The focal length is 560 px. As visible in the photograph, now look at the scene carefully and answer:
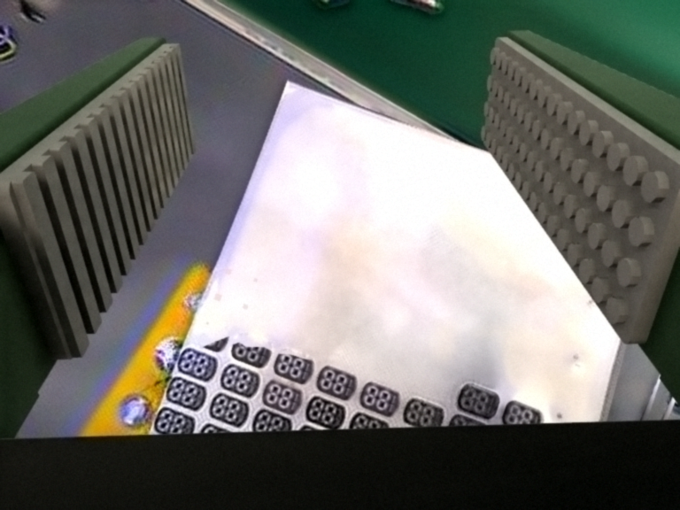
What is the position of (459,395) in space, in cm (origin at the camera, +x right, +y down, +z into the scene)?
(5.9, 7.0, 27.6)

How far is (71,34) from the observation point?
30.8 centimetres

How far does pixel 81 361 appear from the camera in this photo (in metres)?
0.281

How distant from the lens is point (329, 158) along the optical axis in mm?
291

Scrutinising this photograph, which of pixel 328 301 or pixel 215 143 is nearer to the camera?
pixel 328 301

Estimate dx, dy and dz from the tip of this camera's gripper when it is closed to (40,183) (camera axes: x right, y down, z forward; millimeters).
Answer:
(-30, 27, -61)

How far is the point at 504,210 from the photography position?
288mm

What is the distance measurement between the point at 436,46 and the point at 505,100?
0.766 ft

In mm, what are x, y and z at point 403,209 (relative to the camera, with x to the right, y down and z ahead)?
(32, -23, 284)

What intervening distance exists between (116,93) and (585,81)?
0.065m

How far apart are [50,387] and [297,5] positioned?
9.63 inches

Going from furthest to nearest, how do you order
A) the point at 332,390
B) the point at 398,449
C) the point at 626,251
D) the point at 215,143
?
the point at 215,143 > the point at 332,390 > the point at 626,251 > the point at 398,449

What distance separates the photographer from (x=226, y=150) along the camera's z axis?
0.298m

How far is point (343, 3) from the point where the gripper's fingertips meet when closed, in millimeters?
227

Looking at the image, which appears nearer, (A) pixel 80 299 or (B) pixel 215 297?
(A) pixel 80 299

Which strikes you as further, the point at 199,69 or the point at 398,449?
the point at 199,69

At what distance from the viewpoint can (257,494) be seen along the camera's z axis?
0.90 inches

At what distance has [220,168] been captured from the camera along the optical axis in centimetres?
29.7

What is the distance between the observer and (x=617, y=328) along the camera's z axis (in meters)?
0.065

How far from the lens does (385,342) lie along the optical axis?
277mm

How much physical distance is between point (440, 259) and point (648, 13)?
0.633 ft

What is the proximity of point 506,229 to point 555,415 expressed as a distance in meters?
0.095

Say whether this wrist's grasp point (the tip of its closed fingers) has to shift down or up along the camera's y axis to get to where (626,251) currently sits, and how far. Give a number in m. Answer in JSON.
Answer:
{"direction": "down", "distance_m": 0.034}

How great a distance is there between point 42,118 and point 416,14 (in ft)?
0.956

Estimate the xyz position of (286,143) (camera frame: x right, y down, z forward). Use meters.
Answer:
(-0.028, -0.059, 0.294)

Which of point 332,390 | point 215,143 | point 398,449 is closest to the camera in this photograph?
point 398,449

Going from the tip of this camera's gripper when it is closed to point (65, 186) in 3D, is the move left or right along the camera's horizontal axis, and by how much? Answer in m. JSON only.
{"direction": "left", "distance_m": 0.029}
